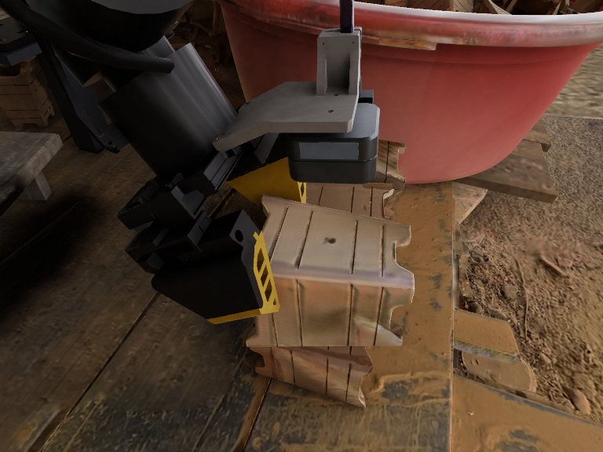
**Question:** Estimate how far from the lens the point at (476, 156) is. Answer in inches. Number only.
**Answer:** 22.9

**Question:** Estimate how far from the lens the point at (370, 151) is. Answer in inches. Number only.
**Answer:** 6.3

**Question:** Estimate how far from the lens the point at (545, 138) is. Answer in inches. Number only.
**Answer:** 32.0

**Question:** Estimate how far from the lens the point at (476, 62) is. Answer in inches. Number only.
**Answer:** 16.9

